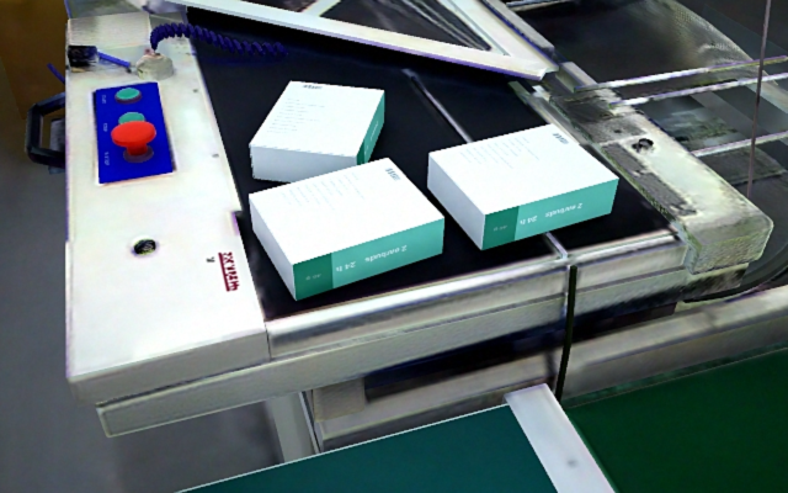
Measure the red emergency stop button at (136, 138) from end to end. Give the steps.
Physical size ≈ 3.6 cm
Endpoints: (112, 138), (153, 138)
Size in the image = 153 - 112 = 41 px
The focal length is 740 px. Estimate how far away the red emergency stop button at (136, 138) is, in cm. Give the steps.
Depth = focal length * physical size / size in the image = 740 * 3.6 / 41 = 65.0 cm
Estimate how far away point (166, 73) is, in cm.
82.8
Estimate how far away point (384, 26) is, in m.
0.868
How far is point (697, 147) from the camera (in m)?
1.139
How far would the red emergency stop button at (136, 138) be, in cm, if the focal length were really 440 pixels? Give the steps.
Depth = focal length * physical size / size in the image = 440 * 3.6 / 41 = 38.6 cm
